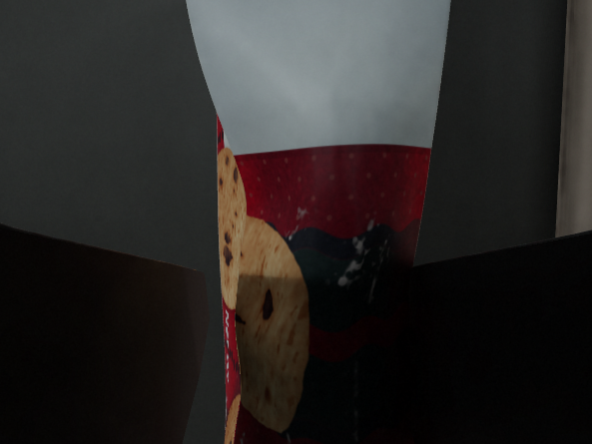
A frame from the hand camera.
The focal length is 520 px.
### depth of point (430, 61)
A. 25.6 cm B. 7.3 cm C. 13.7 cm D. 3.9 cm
B

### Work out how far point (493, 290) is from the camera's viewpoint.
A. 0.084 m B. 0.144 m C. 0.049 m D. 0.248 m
C

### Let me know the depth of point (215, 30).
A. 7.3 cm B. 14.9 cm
A

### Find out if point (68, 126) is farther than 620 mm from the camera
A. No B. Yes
A

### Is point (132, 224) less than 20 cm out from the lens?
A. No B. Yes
A

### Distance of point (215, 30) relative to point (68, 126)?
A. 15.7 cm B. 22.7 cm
B

